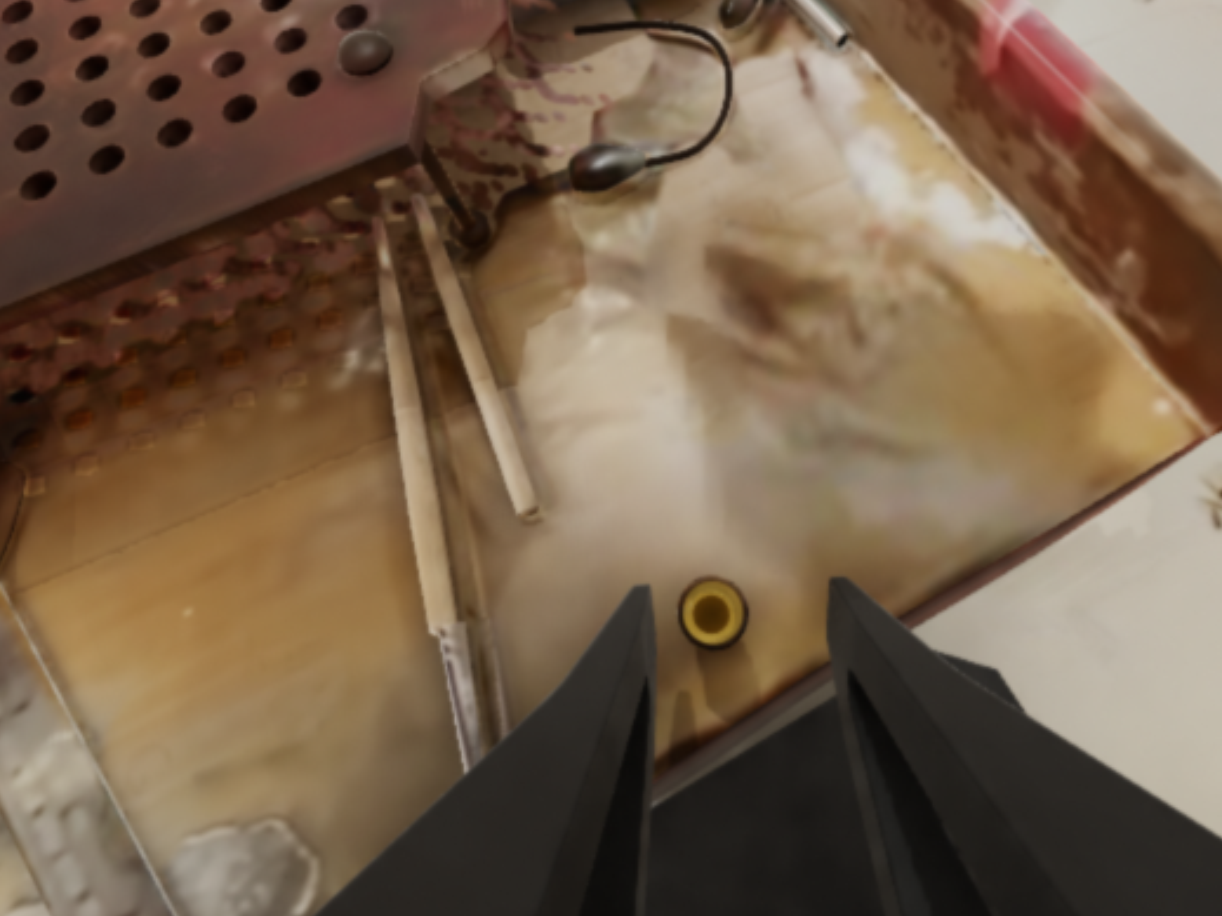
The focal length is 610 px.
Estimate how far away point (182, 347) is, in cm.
17.6
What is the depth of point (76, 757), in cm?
14.0
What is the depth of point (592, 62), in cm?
20.9
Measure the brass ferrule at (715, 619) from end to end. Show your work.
Actual span ≈ 1.3 cm
Endpoints: (695, 579), (729, 647)
Span in the image = sqrt((729 - 695)^2 + (647 - 579)^2) = 76 px
